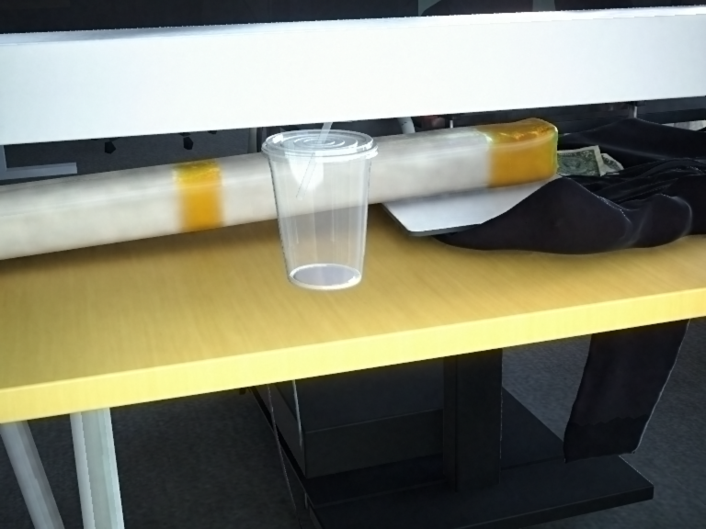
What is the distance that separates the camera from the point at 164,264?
0.89 meters

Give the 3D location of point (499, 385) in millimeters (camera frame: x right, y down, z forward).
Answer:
(233, 192, 1590)

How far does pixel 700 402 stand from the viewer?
212.0 cm

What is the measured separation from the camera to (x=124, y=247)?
941 millimetres

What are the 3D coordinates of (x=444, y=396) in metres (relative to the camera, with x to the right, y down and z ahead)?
(0.148, 0.214, 1.621)

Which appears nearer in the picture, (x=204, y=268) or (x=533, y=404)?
(x=204, y=268)

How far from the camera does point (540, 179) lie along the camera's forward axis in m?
1.03

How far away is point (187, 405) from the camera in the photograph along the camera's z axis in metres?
2.18

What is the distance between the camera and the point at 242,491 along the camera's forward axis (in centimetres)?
183.6

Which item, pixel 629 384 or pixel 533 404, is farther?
pixel 533 404

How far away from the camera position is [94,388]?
67.1cm

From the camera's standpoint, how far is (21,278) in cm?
86.4

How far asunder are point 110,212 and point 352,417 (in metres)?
0.88

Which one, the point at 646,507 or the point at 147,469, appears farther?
the point at 147,469

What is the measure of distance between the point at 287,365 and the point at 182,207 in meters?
0.26

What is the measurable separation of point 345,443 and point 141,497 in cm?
42.6

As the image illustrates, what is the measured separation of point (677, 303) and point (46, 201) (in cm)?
53.7
